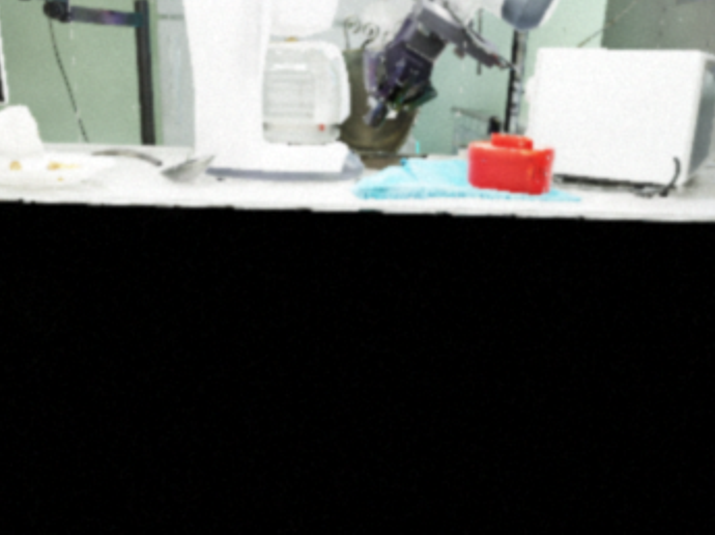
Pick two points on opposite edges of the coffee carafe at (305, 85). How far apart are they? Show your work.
Real size ≈ 14.0 cm
Edge pixels: (305, 41), (305, 143)
Size in pixels = 143 − 41 = 102 px
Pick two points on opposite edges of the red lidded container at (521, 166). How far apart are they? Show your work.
Real size ≈ 11.7 cm
Edge pixels: (468, 158), (553, 169)
Size in pixels = √((553 − 468)² + (169 − 158)²) = 86 px
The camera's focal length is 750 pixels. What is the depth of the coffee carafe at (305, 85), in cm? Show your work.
Depth = focal length × real size ÷ size in pixels = 750 × 14.0 ÷ 102 = 102.9 cm
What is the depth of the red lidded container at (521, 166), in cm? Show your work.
Depth = focal length × real size ÷ size in pixels = 750 × 11.7 ÷ 86 = 102.0 cm
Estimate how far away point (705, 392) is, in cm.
101.4
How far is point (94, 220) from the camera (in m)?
0.926
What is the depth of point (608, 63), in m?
1.068
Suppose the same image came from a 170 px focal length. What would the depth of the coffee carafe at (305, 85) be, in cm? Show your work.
Depth = focal length × real size ÷ size in pixels = 170 × 14.0 ÷ 102 = 23.3 cm
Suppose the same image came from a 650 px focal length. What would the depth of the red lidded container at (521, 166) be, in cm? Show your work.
Depth = focal length × real size ÷ size in pixels = 650 × 11.7 ÷ 86 = 88.4 cm
